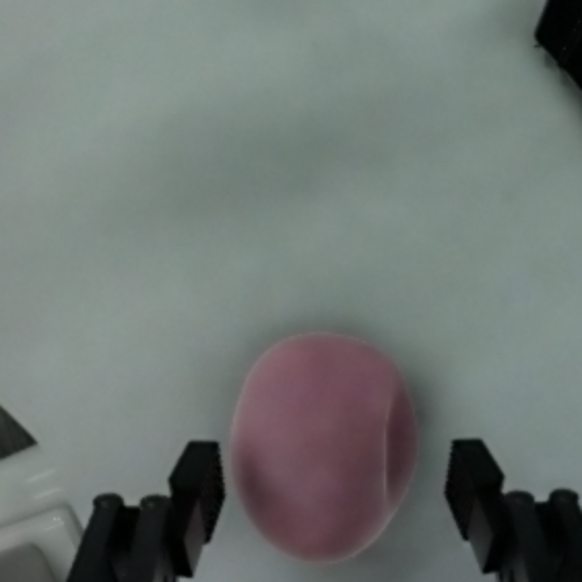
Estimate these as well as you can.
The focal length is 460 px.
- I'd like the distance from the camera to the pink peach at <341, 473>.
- 4.3 inches
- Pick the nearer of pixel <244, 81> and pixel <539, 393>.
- pixel <539, 393>
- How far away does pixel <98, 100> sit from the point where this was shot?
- 7.9 inches
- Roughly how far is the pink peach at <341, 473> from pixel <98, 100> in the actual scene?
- 7.9 inches
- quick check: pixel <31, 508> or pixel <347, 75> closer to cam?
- pixel <347, 75>
